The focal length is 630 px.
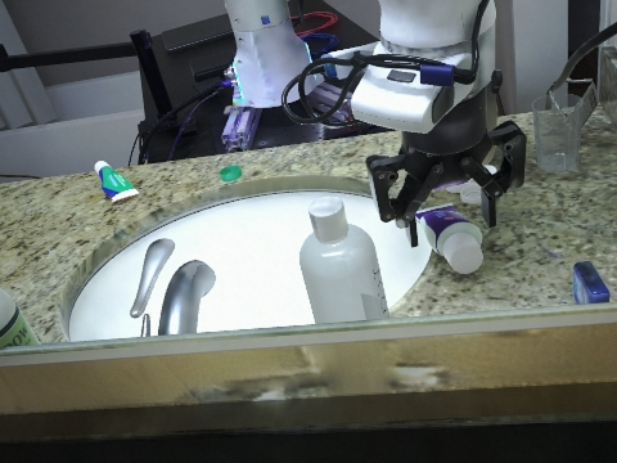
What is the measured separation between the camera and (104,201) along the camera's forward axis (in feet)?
2.963

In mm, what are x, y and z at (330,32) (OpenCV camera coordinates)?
(61, -540, 1726)

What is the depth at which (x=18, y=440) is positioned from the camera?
44.3cm

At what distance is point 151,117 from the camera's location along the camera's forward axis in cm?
148.5

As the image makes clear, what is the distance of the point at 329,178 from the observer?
0.825 m

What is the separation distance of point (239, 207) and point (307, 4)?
4.402 feet

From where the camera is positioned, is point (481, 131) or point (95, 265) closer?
point (481, 131)

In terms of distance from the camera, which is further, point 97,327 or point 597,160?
point 97,327

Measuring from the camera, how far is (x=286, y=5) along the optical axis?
114.3cm

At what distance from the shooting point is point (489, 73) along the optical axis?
1.580 feet

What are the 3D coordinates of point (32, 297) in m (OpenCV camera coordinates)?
(-0.315, 0.076, 0.737)

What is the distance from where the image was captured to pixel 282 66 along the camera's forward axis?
1.165 meters

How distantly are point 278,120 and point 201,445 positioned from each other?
943 mm

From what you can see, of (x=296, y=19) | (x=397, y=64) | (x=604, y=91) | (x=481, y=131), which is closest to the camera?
(x=397, y=64)

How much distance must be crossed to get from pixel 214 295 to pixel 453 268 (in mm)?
393

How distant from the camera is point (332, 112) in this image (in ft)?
1.711

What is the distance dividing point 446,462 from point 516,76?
63.63 inches

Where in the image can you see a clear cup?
(562,126)
